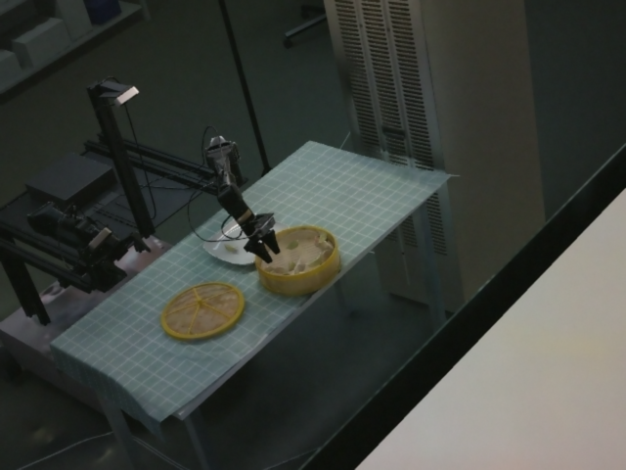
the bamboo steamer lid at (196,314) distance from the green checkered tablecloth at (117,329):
0.26 metres.
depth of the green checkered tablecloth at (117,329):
3.32 metres.
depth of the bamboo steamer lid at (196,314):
3.24 metres.
